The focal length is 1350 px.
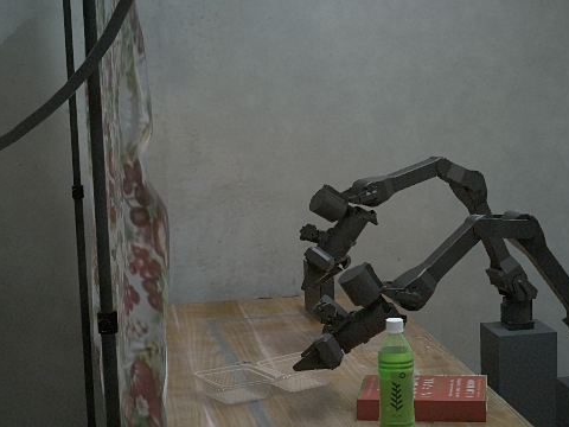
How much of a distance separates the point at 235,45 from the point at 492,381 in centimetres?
108.1

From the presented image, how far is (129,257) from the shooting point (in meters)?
1.892

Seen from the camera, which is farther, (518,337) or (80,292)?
(80,292)

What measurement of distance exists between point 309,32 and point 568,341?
1108mm

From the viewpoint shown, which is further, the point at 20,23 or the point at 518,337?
the point at 20,23

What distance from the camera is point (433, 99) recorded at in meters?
3.568

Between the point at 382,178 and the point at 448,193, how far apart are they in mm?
700

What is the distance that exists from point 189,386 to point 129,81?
107.6 cm

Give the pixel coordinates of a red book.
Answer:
(455, 393)

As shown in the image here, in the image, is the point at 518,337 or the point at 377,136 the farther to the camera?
the point at 377,136

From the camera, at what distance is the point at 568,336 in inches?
145.92

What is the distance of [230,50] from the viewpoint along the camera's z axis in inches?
137.03

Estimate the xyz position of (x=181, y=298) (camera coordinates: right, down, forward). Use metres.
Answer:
(-0.270, 0.223, 3.550)

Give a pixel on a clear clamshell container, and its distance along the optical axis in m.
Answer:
[241,377], 2.726 m

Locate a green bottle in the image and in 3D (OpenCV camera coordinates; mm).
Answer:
(391, 363), at (185, 259, 2327)

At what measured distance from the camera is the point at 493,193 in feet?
11.892

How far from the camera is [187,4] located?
11.321 feet

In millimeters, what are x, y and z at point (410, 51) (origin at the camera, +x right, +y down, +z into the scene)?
(332, -426, 3543)

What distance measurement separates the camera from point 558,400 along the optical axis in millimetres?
2714

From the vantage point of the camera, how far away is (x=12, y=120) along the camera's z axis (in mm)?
3431
